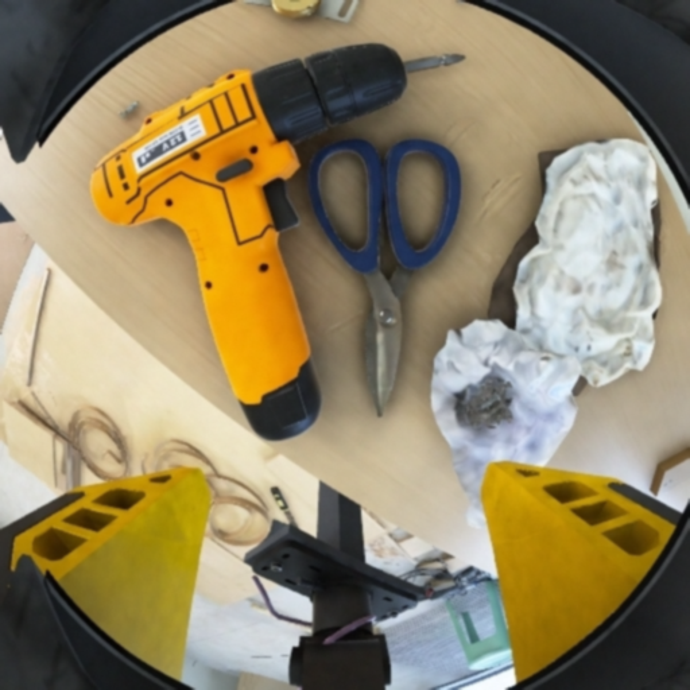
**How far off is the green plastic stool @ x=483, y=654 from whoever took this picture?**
1.194 metres

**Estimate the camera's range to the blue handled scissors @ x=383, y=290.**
0.211 metres

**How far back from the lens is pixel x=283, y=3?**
0.140 metres

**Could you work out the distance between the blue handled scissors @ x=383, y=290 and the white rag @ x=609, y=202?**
0.178 metres

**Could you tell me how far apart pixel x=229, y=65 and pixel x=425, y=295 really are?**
0.197 metres

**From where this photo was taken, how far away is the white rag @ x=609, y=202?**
0.187 metres

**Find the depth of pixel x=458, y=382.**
0.215 metres

